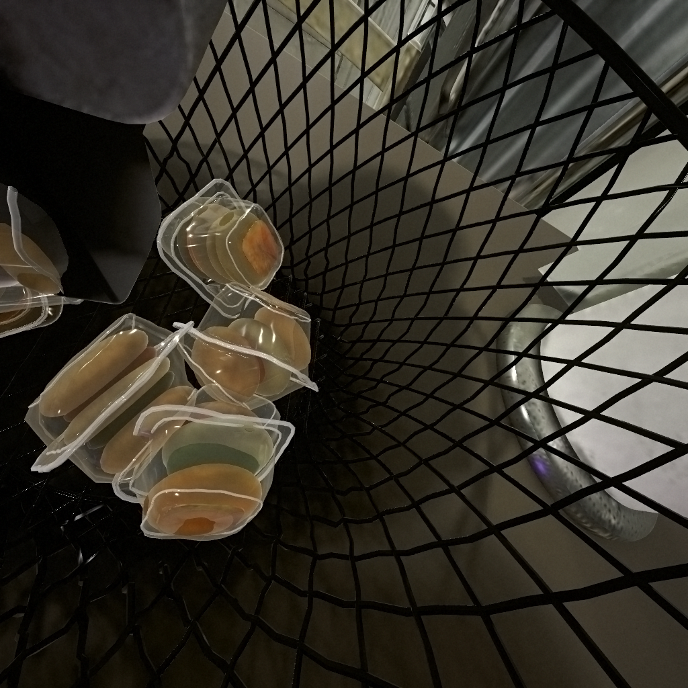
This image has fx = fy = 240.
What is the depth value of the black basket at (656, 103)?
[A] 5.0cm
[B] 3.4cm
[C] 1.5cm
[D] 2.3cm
[A]
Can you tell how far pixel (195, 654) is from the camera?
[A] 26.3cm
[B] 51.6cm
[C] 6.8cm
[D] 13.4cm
[C]
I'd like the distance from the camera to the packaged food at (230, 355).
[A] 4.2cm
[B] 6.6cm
[B]
